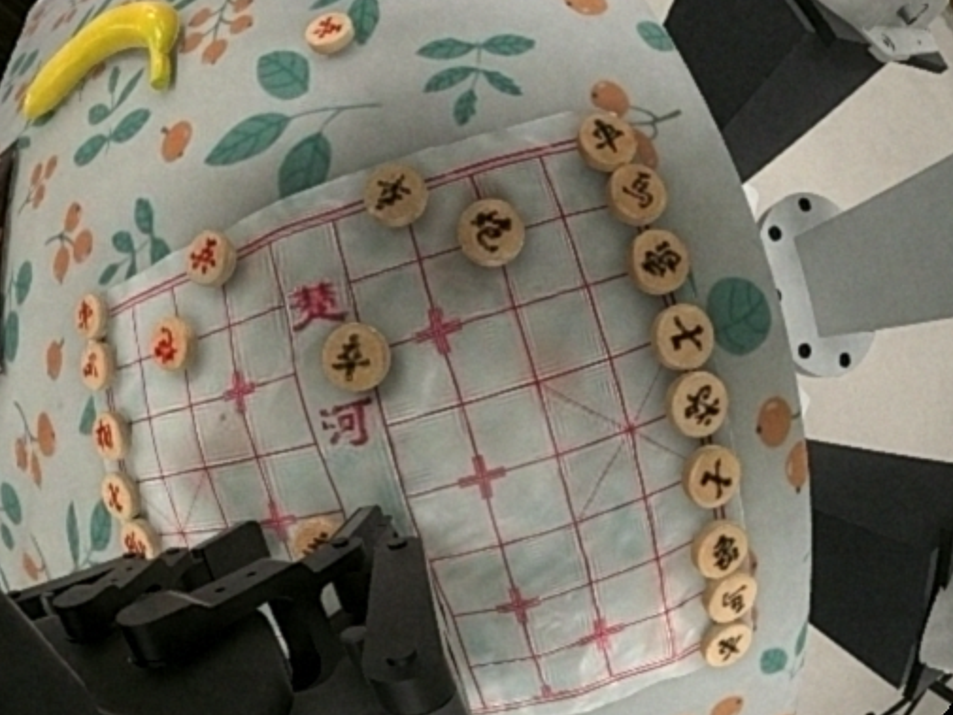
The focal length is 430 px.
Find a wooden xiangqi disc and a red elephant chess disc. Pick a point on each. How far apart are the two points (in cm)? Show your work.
Wooden xiangqi disc: pixel (351, 355), depth ≈ 15.1 cm
Red elephant chess disc: pixel (116, 425), depth ≈ 15.6 cm
Gap across the image ≈ 13.3 cm
Depth gap = 15.6 − 15.1 = 0.5 cm
Distance = √(gap across the image² + depth gap²) = √(13.3² + 0.5²) = 13.3 cm
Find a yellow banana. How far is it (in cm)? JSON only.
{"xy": [148, 25], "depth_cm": 17.1}
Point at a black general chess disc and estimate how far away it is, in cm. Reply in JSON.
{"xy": [687, 400], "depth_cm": 14.1}
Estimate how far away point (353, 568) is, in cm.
9.4
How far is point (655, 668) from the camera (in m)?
0.135
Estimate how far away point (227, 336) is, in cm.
16.6
